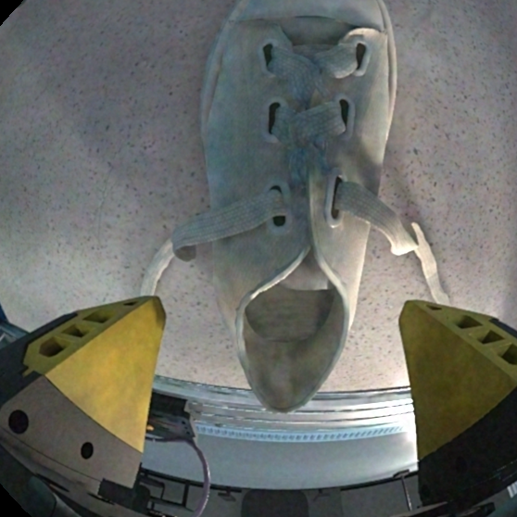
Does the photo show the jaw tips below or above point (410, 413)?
Above.
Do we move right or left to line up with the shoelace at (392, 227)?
right
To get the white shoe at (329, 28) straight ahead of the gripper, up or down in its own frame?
Up.
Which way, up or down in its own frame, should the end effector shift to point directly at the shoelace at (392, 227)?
Up.
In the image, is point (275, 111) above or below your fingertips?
Above.
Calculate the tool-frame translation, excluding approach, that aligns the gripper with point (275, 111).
Left 0.002 m, up 0.073 m.
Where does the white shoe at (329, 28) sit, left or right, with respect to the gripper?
right
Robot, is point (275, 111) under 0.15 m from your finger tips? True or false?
True.
